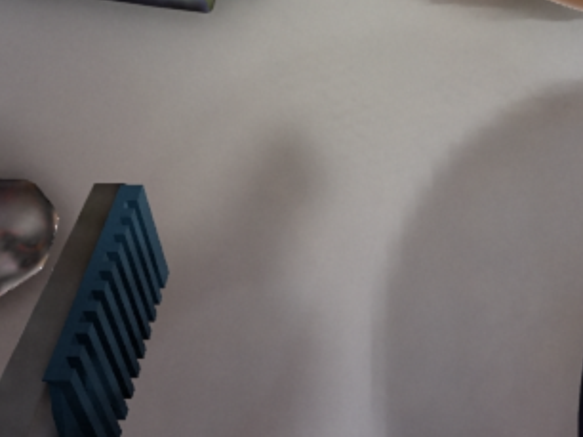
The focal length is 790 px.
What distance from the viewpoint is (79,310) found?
0.419 ft

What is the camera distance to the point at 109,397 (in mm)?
136

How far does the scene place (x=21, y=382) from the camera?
0.12 metres

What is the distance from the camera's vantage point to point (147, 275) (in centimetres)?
15.2
